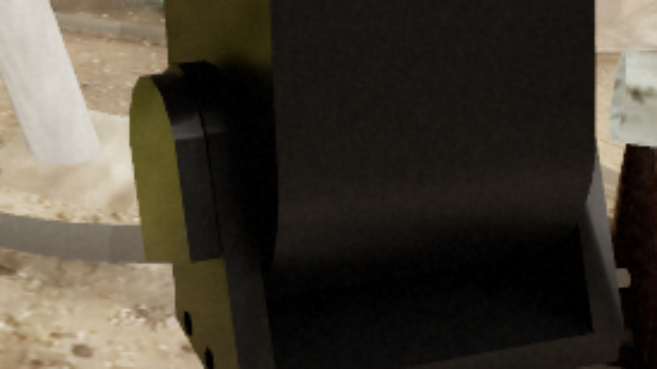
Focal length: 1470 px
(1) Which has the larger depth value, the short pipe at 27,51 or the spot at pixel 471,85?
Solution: The short pipe at 27,51
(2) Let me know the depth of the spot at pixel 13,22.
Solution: 604 millimeters
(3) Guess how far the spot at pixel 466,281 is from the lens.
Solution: 315 millimeters
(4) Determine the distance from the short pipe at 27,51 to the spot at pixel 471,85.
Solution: 368 millimeters
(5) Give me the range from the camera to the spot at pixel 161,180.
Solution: 283 millimeters
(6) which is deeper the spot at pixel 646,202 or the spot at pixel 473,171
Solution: The spot at pixel 646,202
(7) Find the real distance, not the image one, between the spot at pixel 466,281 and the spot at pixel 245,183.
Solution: 63 millimeters
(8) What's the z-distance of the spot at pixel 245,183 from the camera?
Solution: 275 millimeters
